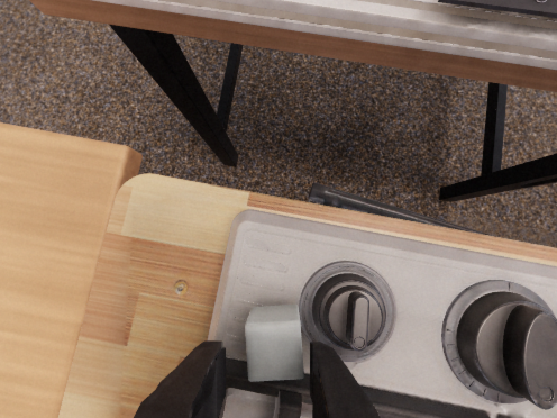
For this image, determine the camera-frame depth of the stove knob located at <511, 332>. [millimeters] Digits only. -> 111
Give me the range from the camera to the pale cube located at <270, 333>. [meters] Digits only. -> 0.104
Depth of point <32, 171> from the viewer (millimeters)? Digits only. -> 180
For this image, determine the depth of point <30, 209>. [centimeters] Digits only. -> 17.7
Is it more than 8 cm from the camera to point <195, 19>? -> yes
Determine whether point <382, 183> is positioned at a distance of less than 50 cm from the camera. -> no
